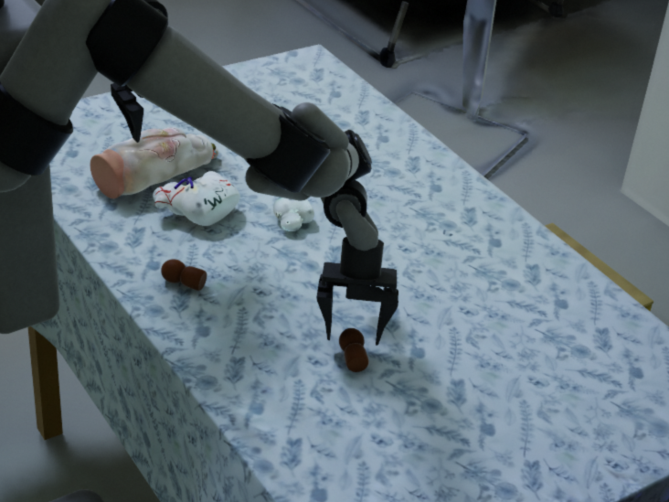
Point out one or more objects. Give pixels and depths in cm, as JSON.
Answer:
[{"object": "small white figurine", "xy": [299, 214], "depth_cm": 200.9}, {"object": "small brown figurine", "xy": [354, 339], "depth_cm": 176.5}]

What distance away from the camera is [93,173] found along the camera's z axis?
6.733 feet

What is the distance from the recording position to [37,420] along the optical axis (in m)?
2.618

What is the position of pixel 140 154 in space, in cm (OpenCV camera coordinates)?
(-30.9, -15.4, 202.2)

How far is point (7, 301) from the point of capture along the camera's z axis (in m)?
1.548

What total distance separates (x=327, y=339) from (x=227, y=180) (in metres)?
0.383

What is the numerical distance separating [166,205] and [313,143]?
2.162 ft

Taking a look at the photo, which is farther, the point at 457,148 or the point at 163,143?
the point at 457,148

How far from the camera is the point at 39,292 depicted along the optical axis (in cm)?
156.8

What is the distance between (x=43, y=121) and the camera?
4.269 ft

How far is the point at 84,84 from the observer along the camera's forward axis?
1316mm

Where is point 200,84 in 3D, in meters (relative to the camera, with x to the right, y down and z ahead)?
(-0.139, -0.173, 1.323)

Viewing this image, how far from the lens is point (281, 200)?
6.621 ft

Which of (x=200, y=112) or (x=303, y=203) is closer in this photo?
(x=200, y=112)

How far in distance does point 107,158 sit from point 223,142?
2.237 feet

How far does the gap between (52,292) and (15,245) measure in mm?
97

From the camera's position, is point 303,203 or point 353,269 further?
point 303,203

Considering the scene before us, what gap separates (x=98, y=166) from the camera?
2032 mm
